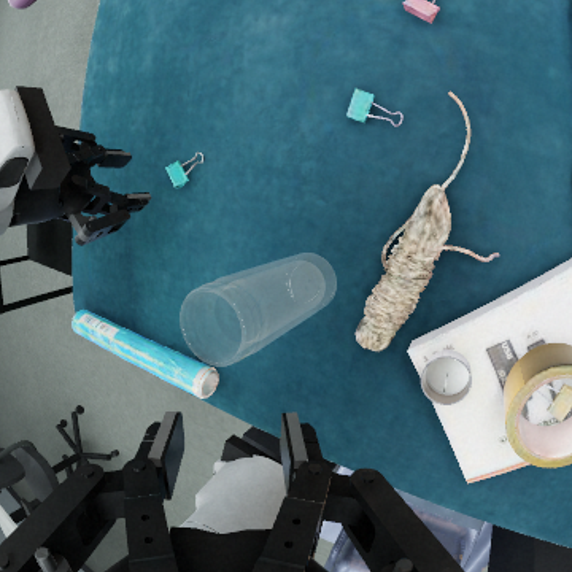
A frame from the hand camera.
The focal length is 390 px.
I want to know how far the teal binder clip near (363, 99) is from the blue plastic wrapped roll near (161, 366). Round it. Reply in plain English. Roughly 0.43 m in a straight line.
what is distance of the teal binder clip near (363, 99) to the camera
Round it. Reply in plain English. I'd estimate 0.36 m.
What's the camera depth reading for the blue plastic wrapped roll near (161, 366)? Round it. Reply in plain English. Estimated at 0.52 m.
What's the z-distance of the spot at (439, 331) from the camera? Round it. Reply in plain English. Approximately 0.37 m.
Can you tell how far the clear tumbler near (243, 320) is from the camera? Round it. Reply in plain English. Roughly 0.26 m.
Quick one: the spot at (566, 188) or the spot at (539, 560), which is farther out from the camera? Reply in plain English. That's the spot at (539, 560).
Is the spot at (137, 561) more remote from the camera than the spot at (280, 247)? no
